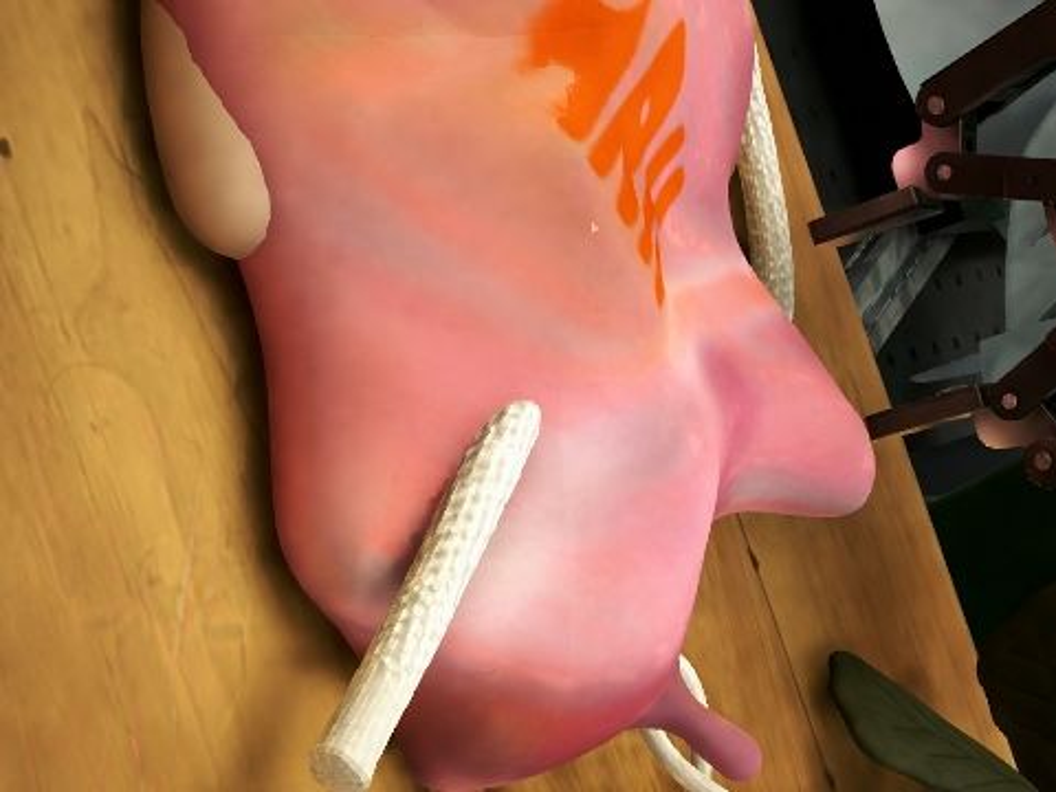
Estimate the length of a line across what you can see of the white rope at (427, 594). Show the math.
Actual size ≈ 1.3 cm
Edges: (404, 583), (455, 607)
Apparent size = √((455 − 404)² + (607 − 583)²) = 56 px
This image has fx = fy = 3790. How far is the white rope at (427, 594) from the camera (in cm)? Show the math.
Depth = focal length × actual size / apparent size = 3790 × 1.3 / 56 = 88.0 cm
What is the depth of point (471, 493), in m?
0.864
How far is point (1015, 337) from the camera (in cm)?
140.5
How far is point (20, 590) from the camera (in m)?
0.786
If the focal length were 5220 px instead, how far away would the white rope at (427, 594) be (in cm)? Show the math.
Depth = focal length × actual size / apparent size = 5220 × 1.3 / 56 = 121.2 cm
